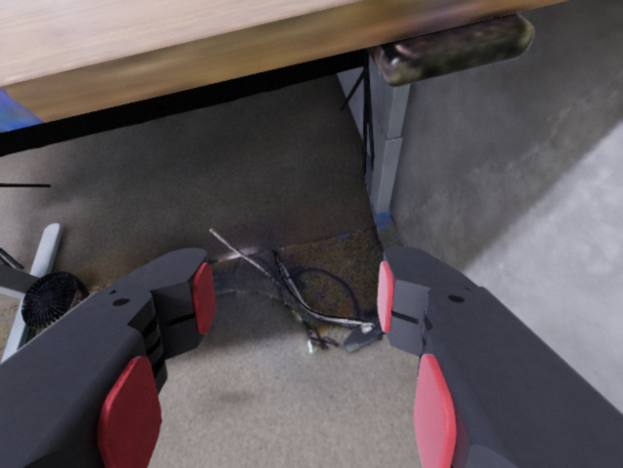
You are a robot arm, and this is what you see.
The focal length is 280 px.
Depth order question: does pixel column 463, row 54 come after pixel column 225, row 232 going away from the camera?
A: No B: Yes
A
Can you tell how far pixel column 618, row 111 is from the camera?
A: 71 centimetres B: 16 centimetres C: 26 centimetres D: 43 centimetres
C
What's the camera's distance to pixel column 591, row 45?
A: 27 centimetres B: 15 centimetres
A
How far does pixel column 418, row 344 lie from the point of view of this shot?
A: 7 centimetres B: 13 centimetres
B
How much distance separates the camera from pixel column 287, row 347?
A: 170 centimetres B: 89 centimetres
B
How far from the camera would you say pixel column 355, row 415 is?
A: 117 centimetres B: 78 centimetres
B
